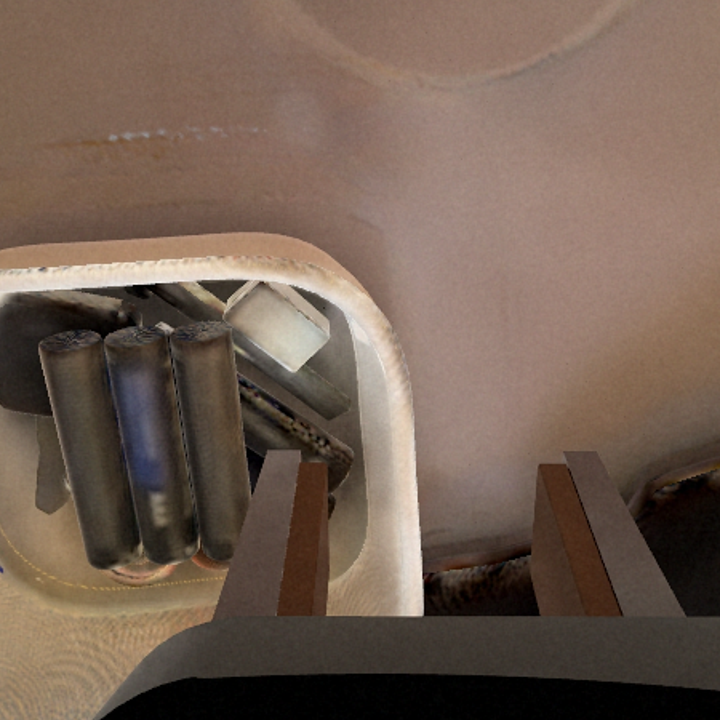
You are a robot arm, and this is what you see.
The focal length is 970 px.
Q1. What is the distance between the camera and the pale rectangular block @ (x=280, y=317)? Answer in a sentence.
A1. The distance between the lens and the pale rectangular block @ (x=280, y=317) is 0.163 m.

Q2. Guess how far the point at (x=85, y=562) is from the lens. Answer in a sentence.
A2. The point at (x=85, y=562) appears at a camera distance of 0.193 m.

Q3. Compute the depth of the point at (x=200, y=490) in camera coordinates. Answer in a sentence.
A3. Judging by eye, the point at (x=200, y=490) is 0.168 m from the camera.

Q4. Which is the far one, the point at (x=90, y=560) or the point at (x=592, y=562)? Answer in a sentence.
A4. Of the pair the point at (x=90, y=560) and the point at (x=592, y=562), the one farther out is the point at (x=90, y=560).

Q5. distance camera the point at (x=676, y=578)
Answer in a sentence.
A5. The distance between the camera and the point at (x=676, y=578) comes out to 0.182 m.

